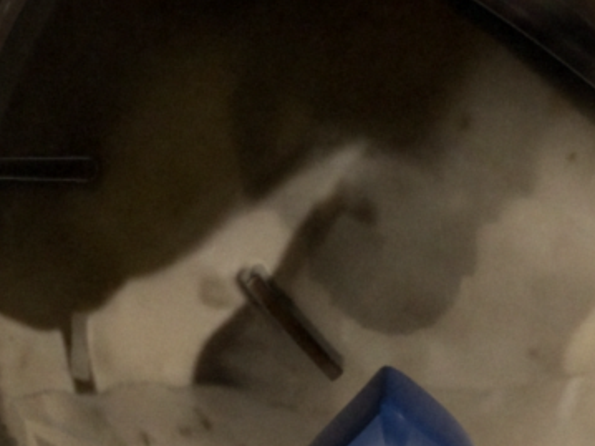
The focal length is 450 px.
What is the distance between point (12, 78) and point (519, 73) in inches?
12.54

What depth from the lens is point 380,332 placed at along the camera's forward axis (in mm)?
213

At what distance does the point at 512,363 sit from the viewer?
199 mm

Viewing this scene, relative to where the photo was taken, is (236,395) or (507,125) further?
(236,395)

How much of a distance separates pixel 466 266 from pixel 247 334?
4.55 inches

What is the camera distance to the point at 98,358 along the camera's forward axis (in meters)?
0.252

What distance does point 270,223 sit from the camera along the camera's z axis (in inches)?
8.71

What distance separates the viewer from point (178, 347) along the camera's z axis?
9.38 inches

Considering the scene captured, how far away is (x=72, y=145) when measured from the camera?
0.247 metres

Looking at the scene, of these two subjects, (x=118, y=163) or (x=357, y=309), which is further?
(x=118, y=163)

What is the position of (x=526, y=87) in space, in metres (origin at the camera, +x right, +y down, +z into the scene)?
(0.109, -0.066, 0.189)

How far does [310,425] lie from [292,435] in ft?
0.042

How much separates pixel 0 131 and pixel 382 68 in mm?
257

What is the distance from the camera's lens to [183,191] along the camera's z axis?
9.08 inches

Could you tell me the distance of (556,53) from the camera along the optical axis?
170mm

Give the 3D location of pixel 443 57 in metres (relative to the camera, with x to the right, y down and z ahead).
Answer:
(0.068, -0.080, 0.197)

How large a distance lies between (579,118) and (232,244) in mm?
185

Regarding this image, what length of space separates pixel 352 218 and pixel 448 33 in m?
0.102

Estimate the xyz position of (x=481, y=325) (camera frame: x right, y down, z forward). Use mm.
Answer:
(87, 52, 202)

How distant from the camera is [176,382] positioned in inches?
9.47
